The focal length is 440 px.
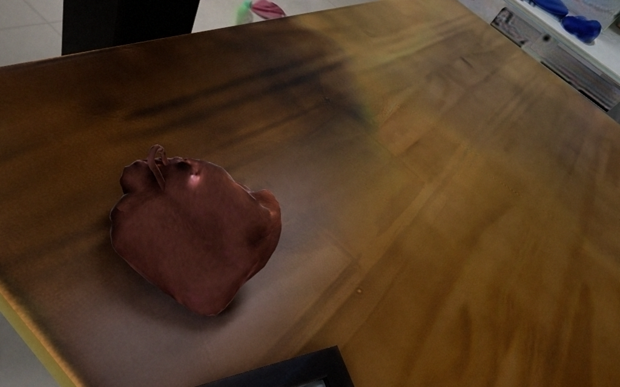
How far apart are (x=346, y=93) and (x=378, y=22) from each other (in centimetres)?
24.9

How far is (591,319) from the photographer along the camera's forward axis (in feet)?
1.411

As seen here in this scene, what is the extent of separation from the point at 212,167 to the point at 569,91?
90.3 centimetres

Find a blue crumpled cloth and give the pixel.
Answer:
(581,26)

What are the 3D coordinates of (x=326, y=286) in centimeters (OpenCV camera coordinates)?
(1.2, 6.8, 31.8)

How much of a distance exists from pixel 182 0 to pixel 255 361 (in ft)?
1.849

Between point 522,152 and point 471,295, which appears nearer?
point 471,295

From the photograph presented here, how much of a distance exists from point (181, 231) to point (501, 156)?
46.4 cm

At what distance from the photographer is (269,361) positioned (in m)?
0.264

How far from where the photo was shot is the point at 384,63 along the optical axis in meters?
0.606

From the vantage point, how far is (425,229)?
0.410 m

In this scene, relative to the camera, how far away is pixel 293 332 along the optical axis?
28.3 centimetres

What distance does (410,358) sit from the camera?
0.309 meters

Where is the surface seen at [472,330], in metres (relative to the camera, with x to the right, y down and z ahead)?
(0.131, 0.111, 0.352)

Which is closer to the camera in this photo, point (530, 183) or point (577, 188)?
point (530, 183)

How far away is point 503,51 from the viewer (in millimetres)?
882

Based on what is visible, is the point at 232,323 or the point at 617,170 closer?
the point at 232,323

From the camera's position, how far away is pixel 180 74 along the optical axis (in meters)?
0.402
